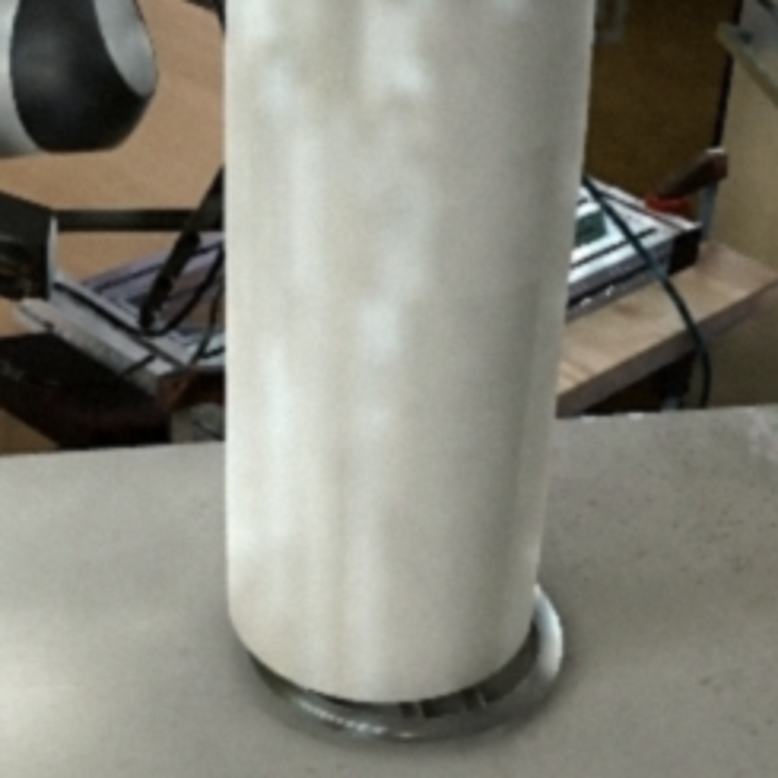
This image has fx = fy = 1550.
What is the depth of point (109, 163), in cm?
140.2
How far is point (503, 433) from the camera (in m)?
0.54
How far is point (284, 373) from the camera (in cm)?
52.2
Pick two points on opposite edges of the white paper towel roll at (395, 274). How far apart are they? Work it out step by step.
Physical span ≈ 11.6 cm
Edge pixels: (226, 274), (570, 274)
Apparent span = 570 - 226 = 344 px
